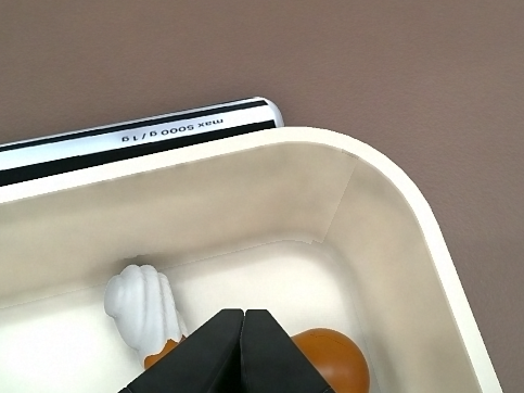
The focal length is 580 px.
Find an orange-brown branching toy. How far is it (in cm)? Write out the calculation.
Pixel: (149, 299)
Edge pixels: (118, 331), (171, 293)
Size in pixels = √((171 - 118)² + (331 - 293)²) = 65 px
True size ≈ 1.8 cm
Depth = focal length · true size / size in pixels = 580 · 1.8 / 65 = 16.1 cm
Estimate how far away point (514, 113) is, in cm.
26.2
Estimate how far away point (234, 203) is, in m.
0.167
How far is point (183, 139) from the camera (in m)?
0.228
